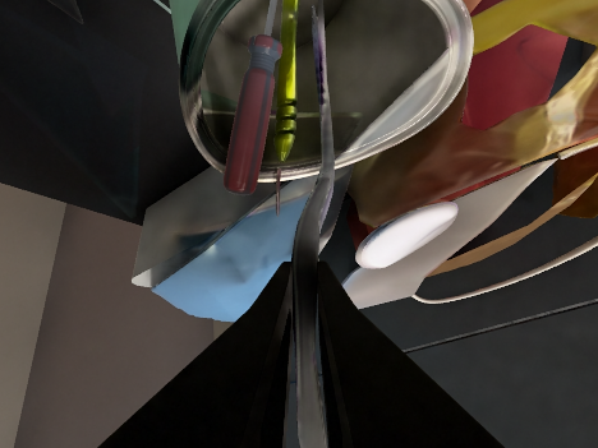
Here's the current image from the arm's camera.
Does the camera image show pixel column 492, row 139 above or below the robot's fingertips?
above
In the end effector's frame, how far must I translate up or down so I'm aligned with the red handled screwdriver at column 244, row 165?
2.9 cm up
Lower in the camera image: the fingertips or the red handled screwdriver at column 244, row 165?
the fingertips
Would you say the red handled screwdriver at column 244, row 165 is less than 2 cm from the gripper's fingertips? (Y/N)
N
